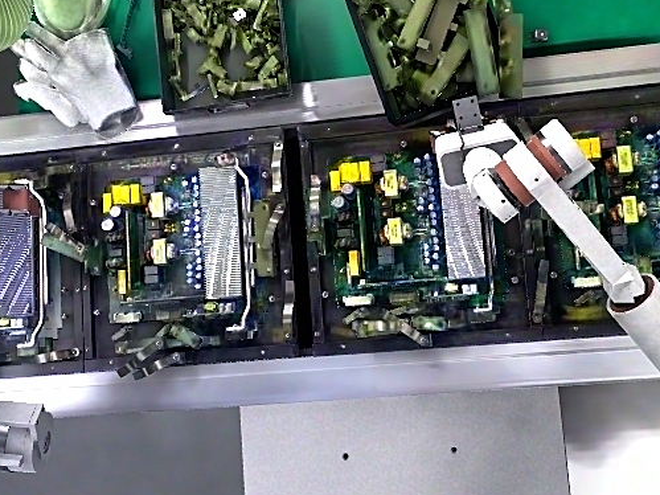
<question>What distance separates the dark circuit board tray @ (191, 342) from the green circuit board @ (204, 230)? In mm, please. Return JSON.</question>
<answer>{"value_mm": 147}</answer>
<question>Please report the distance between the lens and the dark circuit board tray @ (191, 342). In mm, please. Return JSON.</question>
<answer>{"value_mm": 1108}</answer>
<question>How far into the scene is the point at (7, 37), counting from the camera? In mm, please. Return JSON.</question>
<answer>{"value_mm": 1041}</answer>
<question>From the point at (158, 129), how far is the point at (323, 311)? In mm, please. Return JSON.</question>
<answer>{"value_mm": 344}</answer>
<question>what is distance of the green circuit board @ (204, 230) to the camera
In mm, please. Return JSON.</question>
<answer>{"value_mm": 1130}</answer>
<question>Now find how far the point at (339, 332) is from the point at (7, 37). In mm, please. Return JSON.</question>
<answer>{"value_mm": 558}</answer>
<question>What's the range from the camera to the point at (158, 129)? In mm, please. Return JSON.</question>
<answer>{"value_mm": 1180}</answer>
